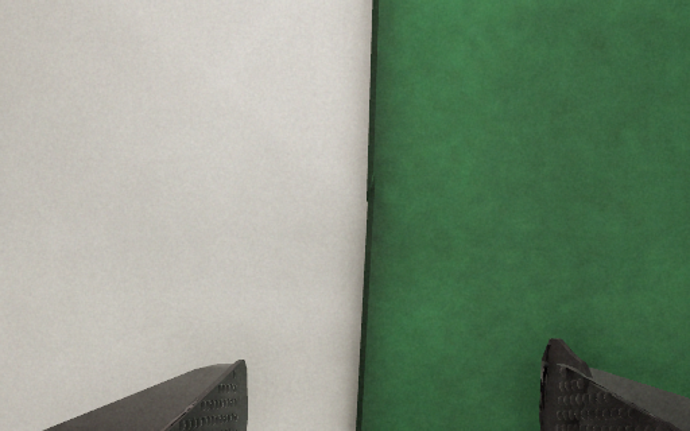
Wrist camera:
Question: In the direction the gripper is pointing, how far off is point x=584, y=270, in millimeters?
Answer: Around 25mm to go.

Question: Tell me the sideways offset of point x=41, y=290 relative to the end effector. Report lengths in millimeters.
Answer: Roughly 69mm to the left for point x=41, y=290.

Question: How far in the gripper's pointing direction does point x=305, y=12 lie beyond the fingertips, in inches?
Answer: About 1.4in, forward only.

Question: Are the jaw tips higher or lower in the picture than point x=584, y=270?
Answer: The jaw tips are lower in the picture.

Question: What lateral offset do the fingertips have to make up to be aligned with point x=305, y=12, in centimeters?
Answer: Approximately 1.4cm to the left.

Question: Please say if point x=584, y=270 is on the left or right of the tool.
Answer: Right, judging by the image.

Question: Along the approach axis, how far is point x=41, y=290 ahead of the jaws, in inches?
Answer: 1.5in in the pointing direction.

